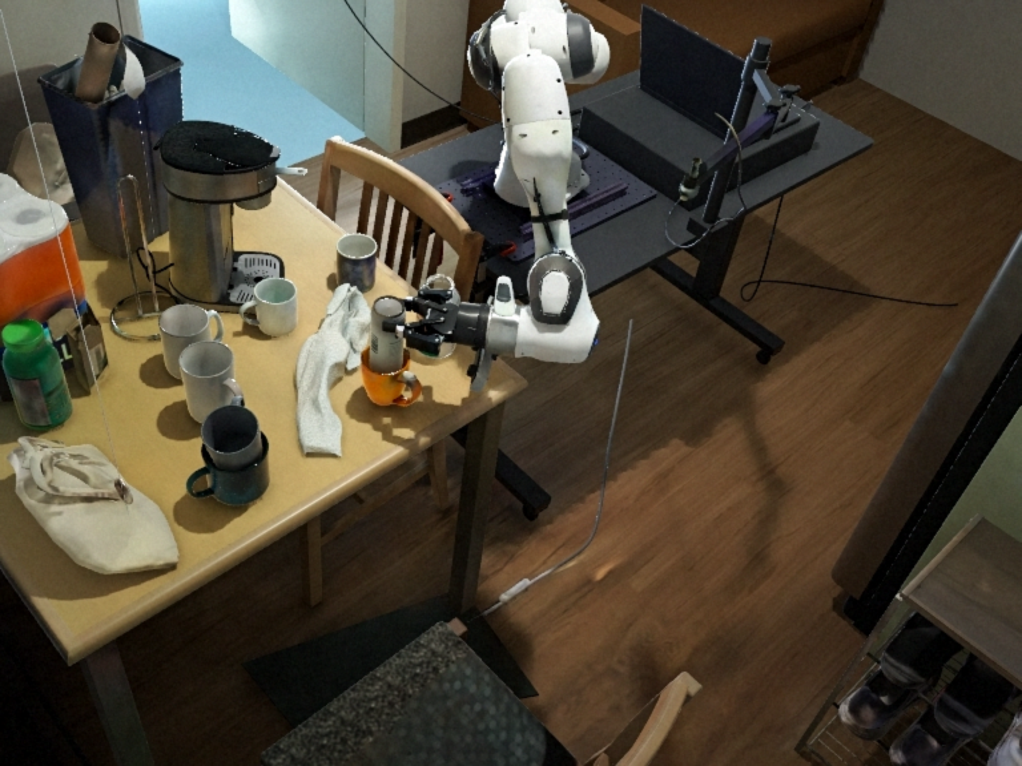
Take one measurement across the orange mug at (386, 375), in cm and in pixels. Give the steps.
Physical span ≈ 9.4 cm
Edges: (361, 375), (414, 375)
Apparent span = 414 − 361 = 53 px
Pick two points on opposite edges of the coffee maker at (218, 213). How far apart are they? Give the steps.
Physical span ≈ 35.3 cm
Edges: (215, 122), (222, 312)
Apparent span = √((222 − 215)² + (312 − 122)²) = 190 px
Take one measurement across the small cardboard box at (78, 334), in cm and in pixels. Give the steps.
Physical span ≈ 15.0 cm
Edges: (63, 308), (106, 380)
Apparent span = √((106 − 63)² + (380 − 308)²) = 84 px
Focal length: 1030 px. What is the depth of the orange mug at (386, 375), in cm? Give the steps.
Depth = focal length × physical span / apparent span = 1030 × 9.4 / 53 = 182.7 cm
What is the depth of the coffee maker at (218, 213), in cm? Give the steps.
Depth = focal length × physical span / apparent span = 1030 × 35.3 / 190 = 191.4 cm
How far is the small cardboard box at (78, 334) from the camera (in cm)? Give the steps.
Depth = focal length × physical span / apparent span = 1030 × 15.0 / 84 = 183.9 cm
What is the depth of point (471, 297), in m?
2.41
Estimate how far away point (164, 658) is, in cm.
229.5
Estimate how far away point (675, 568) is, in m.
2.62
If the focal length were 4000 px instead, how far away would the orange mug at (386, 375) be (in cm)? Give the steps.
Depth = focal length × physical span / apparent span = 4000 × 9.4 / 53 = 709.4 cm
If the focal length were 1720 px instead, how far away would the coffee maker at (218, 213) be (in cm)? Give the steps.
Depth = focal length × physical span / apparent span = 1720 × 35.3 / 190 = 319.6 cm
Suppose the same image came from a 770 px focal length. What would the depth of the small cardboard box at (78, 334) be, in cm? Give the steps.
Depth = focal length × physical span / apparent span = 770 × 15.0 / 84 = 137.5 cm
